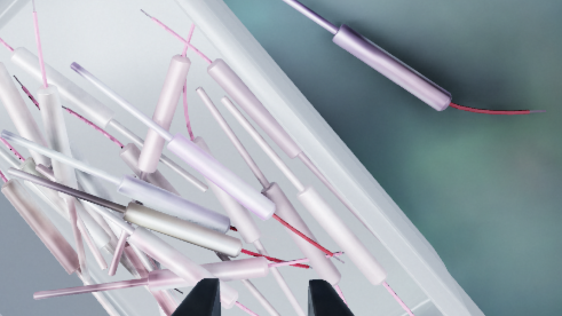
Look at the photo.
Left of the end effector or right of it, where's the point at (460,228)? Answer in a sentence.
Horizontally, the point at (460,228) is offset from the gripper to the right.
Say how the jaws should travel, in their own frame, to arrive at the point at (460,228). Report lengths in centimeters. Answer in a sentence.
The hand-frame displacement from the fingertips to the point at (460,228) is 5.8 cm right, 4.1 cm down and 8.2 cm forward.
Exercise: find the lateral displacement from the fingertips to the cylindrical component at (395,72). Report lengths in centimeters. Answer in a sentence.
Seen from the wrist camera, the cylindrical component at (395,72) is offset from the fingertips by 3.5 cm right.
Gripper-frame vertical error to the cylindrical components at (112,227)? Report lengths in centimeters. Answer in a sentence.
The TCP, moving up or down in the gripper's own frame to center on the cylindrical components at (112,227), needs to go 4.7 cm down.
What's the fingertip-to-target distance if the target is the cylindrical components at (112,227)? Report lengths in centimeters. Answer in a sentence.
Measured at the fingertips, my distance to the cylindrical components at (112,227) is 11.1 cm.
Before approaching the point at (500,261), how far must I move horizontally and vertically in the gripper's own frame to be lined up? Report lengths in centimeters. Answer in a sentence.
The sideways and vertical offset from the gripper's axis to the point at (500,261) is 6.9 cm right and 5.1 cm down.
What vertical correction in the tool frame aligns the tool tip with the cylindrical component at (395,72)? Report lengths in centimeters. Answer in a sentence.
In the gripper frame, the vertical correction needed to align with the cylindrical component at (395,72) is 0.7 cm up.
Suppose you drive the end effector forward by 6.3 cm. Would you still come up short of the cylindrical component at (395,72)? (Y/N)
Y
